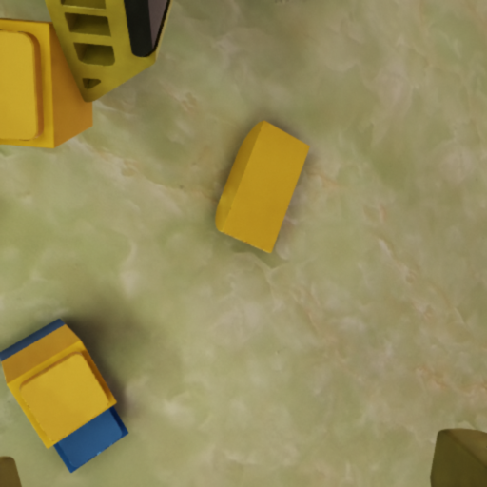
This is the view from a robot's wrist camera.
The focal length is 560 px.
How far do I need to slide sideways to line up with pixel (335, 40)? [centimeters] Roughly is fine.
7 cm right
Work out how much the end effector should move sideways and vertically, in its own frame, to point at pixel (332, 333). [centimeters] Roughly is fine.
7 cm right, then 13 cm down
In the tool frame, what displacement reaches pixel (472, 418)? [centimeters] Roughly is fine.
18 cm right, then 22 cm down, then 24 cm forward
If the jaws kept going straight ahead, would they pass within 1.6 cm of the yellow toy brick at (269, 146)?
No
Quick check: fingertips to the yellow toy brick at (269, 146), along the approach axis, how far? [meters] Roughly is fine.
0.22 m
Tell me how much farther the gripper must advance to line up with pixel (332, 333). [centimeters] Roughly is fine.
22 cm
